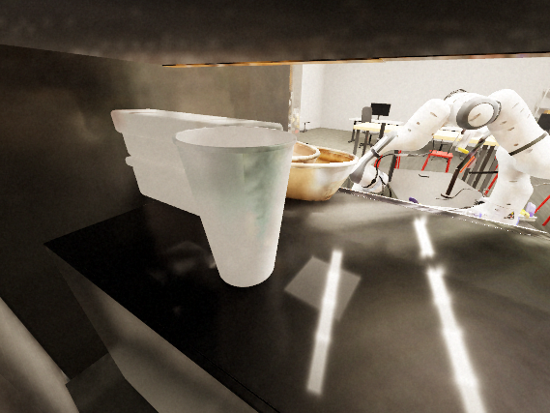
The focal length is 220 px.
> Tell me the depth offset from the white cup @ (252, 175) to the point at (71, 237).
5.5 inches
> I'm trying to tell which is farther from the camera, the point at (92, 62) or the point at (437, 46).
the point at (92, 62)
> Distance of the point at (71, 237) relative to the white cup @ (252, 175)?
10.5 inches
